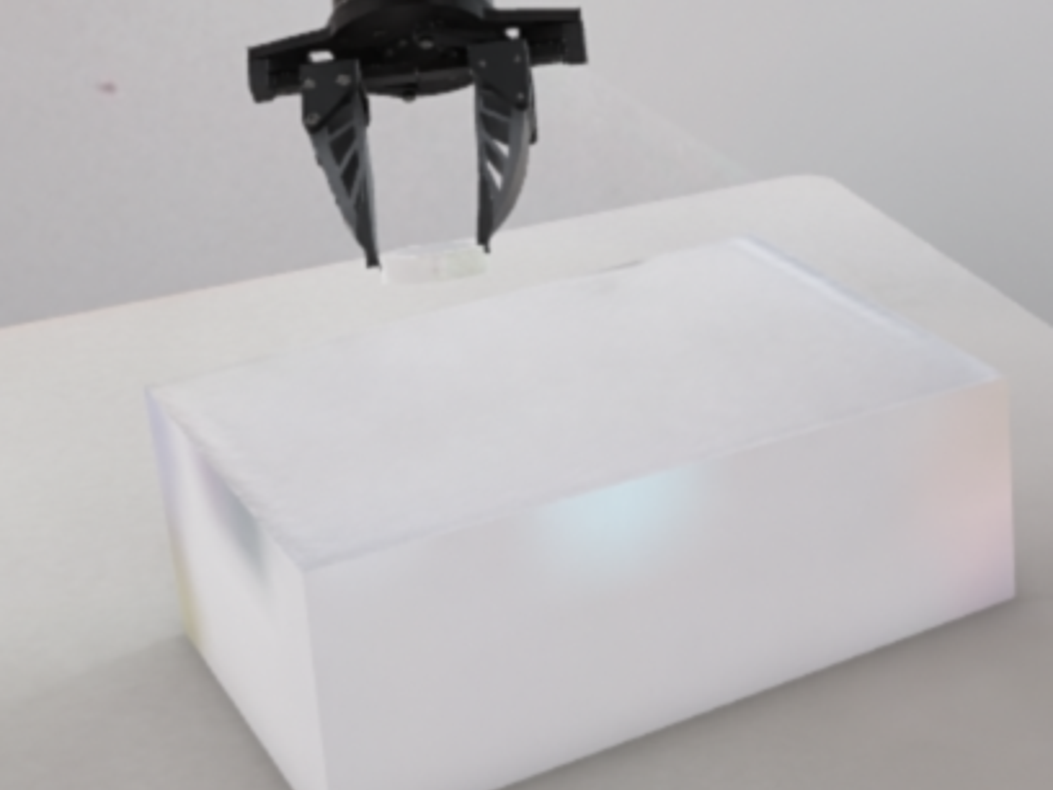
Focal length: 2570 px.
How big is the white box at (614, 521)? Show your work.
Actual size: about 39.3 cm
Edge pixels: (186, 630), (1008, 421)
Size in pixels = sqrt((1008 - 186)^2 + (630 - 421)^2) = 848 px
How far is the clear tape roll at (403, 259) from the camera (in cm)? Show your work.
Actual size: about 4.4 cm
Edge pixels: (382, 269), (487, 255)
Size in pixels = sqrt((487 - 382)^2 + (269 - 255)^2) = 106 px
Depth = focal length * actual size / size in pixels = 2570 * 4.4 / 106 = 106.7 cm
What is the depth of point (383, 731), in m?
1.063
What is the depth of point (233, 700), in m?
1.202
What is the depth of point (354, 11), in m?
1.096
